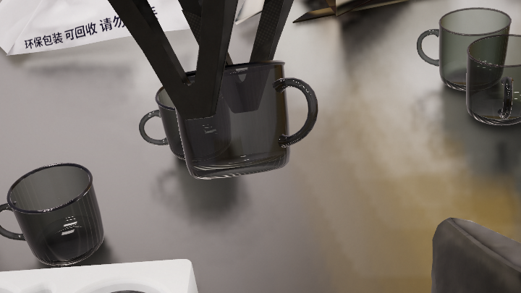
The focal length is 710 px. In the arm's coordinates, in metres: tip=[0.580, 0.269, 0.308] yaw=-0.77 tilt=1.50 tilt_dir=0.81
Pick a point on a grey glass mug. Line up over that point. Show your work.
Grey glass mug: pixel (251, 88)
Going straight down, the gripper lands: below the image
Error right in the image ~ 0.012 m
Error up in the image ~ 0.194 m
Image right, in the arm's axes = (cos(yaw), sin(yaw)) = (cos(-0.77), sin(-0.77)) = (0.718, -0.696)
Image up, in the arm's axes = (-sin(yaw), cos(yaw)) = (0.696, 0.718)
Move = error right * image right + error up * image up = 0.012 * (0.718, -0.696) + 0.194 * (0.696, 0.718) = (0.144, 0.131) m
Target = tip + move = (0.580, 0.269) + (0.144, 0.131) = (0.724, 0.400) m
Length of the move = sqrt(0.144**2 + 0.131**2) = 0.195 m
Already lined up (within 0.02 m)? 0.195 >= 0.02, so no
